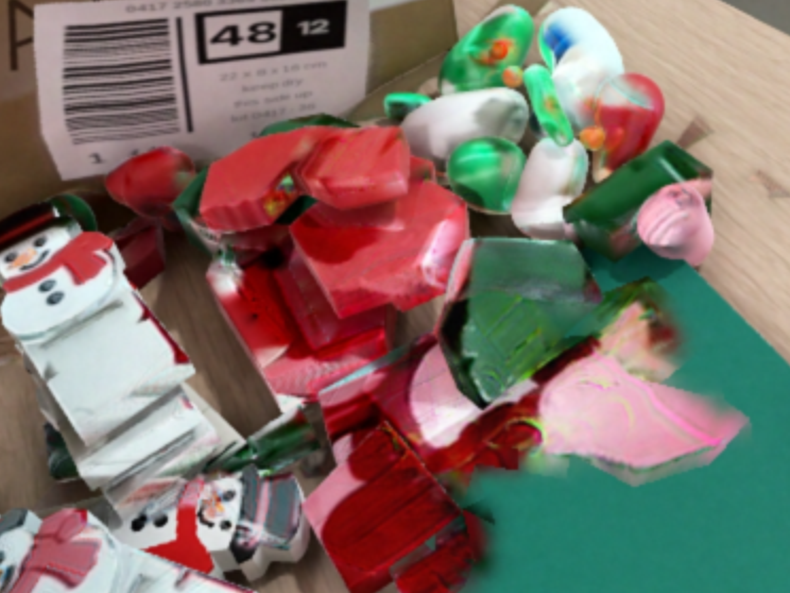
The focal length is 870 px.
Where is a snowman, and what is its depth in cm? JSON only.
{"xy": [64, 290], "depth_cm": 23.1}
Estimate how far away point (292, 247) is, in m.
0.274
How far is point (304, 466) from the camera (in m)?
0.240
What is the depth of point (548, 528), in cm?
20.6
